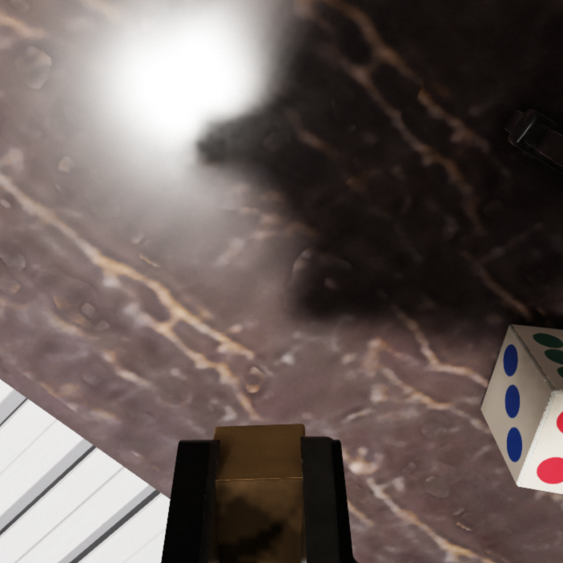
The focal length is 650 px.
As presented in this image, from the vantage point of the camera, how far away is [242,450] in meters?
0.11

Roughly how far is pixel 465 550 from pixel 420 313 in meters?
0.16

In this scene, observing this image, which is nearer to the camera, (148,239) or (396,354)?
(148,239)

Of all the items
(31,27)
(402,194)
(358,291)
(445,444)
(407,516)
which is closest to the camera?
(31,27)

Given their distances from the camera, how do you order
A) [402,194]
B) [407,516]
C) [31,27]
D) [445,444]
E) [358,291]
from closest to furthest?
[31,27] < [402,194] < [358,291] < [445,444] < [407,516]

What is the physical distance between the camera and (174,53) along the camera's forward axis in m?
0.26

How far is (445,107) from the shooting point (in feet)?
0.87

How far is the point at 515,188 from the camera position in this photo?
281mm

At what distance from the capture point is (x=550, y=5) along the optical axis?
0.25 metres

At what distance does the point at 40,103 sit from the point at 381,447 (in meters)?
0.23

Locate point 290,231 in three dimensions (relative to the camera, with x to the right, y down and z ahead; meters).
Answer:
(0.004, -0.023, 0.289)

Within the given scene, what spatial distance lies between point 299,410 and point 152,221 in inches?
4.82

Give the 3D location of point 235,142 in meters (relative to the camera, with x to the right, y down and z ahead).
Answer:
(-0.020, -0.059, 0.272)

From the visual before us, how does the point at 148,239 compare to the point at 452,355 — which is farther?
the point at 452,355

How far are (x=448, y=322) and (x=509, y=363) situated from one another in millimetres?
33

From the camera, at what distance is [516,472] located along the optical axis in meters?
0.28

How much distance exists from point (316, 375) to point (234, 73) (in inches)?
5.89

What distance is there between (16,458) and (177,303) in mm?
132

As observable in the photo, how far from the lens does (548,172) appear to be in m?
0.28

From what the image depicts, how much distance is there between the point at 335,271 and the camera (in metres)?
0.30

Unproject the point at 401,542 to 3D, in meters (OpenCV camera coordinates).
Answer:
(0.069, 0.149, 0.371)

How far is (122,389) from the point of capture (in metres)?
0.33

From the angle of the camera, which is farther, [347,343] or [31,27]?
[347,343]
